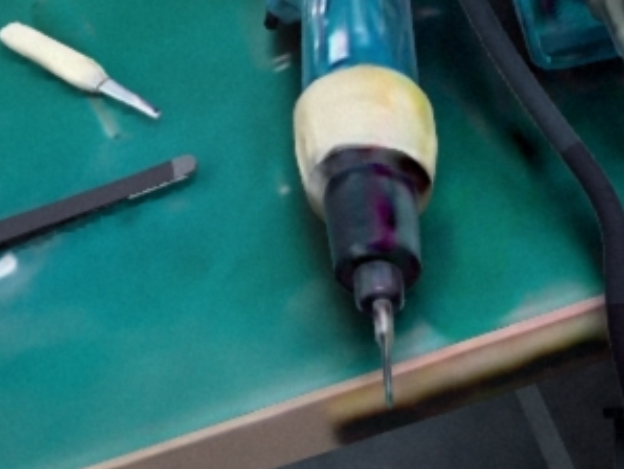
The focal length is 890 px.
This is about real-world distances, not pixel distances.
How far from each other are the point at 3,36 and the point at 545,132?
0.698 feet

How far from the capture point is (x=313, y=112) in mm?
209

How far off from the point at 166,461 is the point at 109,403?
2.2cm

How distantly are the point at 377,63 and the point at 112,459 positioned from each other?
0.115 metres

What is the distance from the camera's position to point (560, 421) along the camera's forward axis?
732 mm

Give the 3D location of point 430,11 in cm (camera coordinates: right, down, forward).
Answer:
(3.6, -6.9, 27.4)

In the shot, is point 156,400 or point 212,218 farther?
point 212,218

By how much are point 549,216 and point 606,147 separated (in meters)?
0.025

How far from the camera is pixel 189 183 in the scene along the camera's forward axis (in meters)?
0.258

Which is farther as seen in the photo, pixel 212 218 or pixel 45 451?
pixel 212 218

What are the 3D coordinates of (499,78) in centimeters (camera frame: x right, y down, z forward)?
(5.2, -4.3, 24.9)

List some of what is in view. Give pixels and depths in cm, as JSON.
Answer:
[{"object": "blue electric screwdriver", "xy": [350, 128], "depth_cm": 20.1}]

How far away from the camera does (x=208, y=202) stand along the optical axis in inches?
9.91

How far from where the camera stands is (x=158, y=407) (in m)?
0.216

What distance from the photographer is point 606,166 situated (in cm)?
22.2

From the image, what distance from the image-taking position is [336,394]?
0.205 m

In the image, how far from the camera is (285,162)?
253 millimetres
